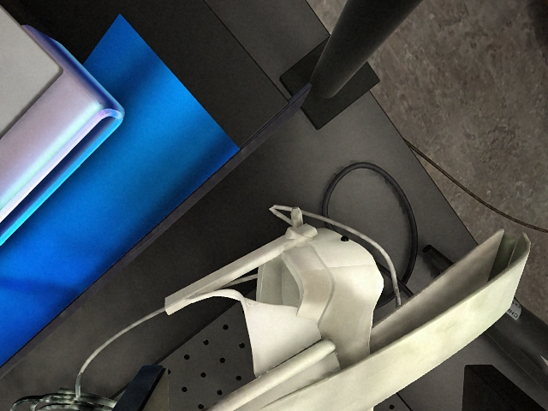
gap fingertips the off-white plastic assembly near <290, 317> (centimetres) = 10
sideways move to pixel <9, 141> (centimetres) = 15 left
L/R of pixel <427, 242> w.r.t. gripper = right
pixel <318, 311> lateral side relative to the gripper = right
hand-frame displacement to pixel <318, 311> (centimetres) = 2 right / 2 down / 9 forward
